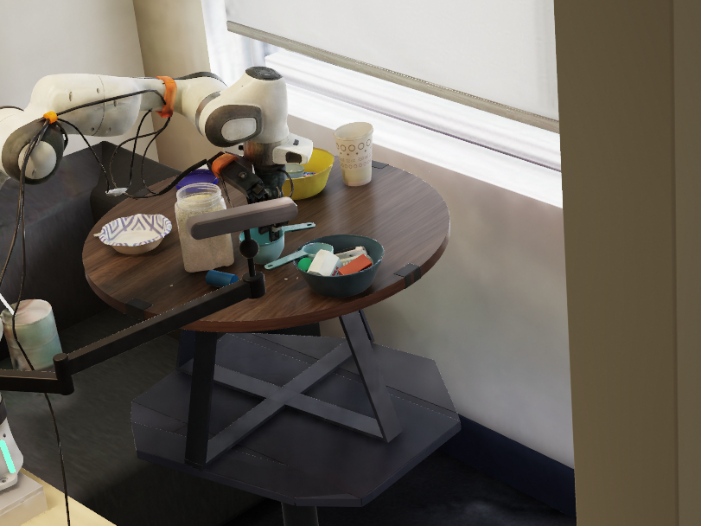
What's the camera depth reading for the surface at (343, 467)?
3.50 m
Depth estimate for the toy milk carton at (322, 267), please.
3.23 m
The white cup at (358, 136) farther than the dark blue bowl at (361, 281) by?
0.49 m
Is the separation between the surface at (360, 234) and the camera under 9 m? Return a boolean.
true
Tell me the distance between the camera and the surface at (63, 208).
4.60 m
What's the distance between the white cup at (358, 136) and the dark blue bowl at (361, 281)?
0.58 m
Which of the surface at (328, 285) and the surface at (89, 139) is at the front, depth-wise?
the surface at (328, 285)
